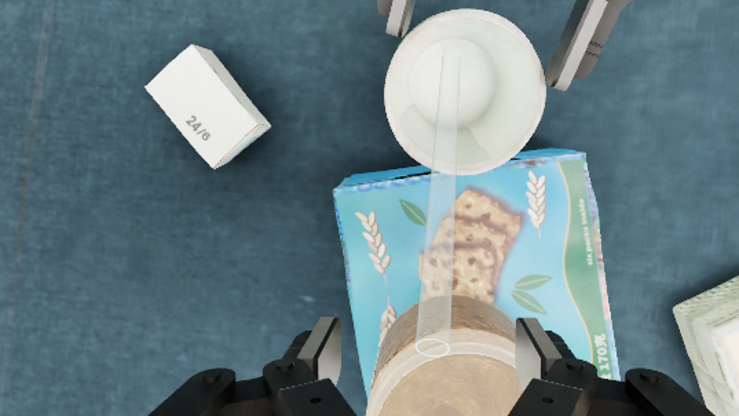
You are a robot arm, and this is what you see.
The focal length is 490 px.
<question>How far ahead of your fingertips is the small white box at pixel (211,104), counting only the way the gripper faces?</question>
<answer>0.097 metres</answer>
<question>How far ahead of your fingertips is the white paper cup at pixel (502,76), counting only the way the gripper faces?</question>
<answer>0.097 metres</answer>
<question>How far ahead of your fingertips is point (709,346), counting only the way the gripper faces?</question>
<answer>0.089 metres</answer>
